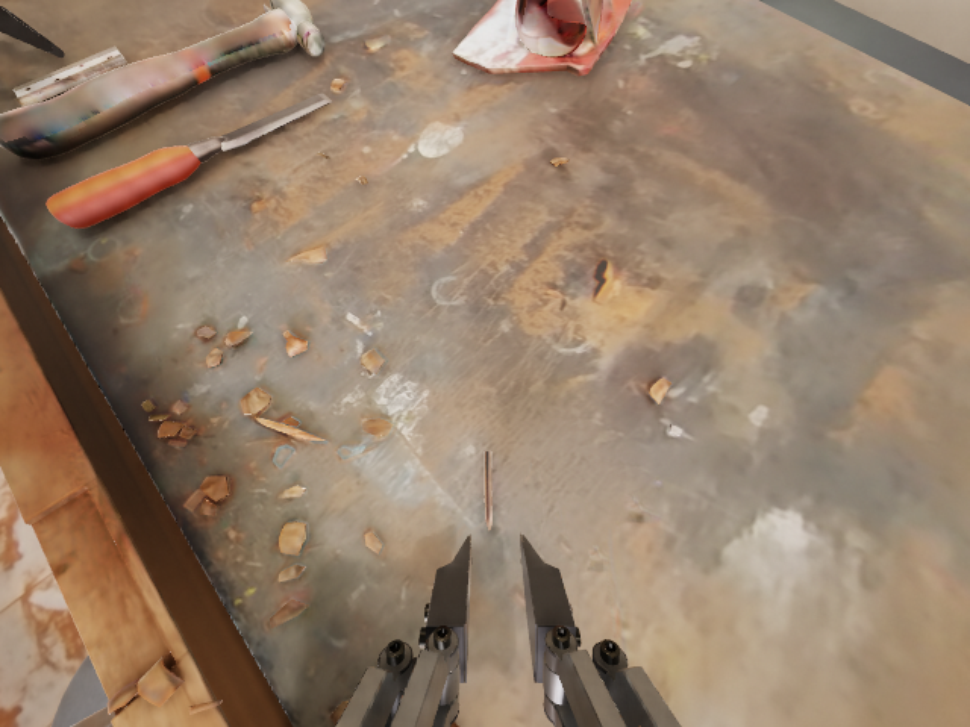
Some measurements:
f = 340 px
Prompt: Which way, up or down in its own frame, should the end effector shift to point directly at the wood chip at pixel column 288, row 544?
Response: The gripper should go down.

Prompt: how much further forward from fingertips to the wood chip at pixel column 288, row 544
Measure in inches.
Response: The wood chip at pixel column 288, row 544 is 1.1 inches ahead.

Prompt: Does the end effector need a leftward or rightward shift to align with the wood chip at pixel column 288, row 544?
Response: Should be left.

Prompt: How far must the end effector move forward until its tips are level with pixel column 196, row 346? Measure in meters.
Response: Pixel column 196, row 346 is 0.085 meters ahead.

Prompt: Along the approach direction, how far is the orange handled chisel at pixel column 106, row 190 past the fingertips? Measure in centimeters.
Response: I'd say 11.4 centimeters.

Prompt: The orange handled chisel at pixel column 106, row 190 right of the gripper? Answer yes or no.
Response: no

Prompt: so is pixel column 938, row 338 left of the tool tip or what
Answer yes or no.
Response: no

